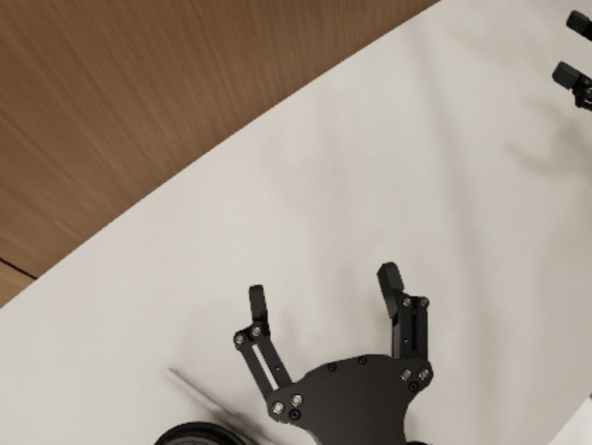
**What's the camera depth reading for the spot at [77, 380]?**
Roughly 15.9 in.

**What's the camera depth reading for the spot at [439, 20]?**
Roughly 22.2 in.

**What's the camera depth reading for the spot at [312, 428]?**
Roughly 7.8 in.

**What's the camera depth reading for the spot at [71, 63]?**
Roughly 12.0 in.

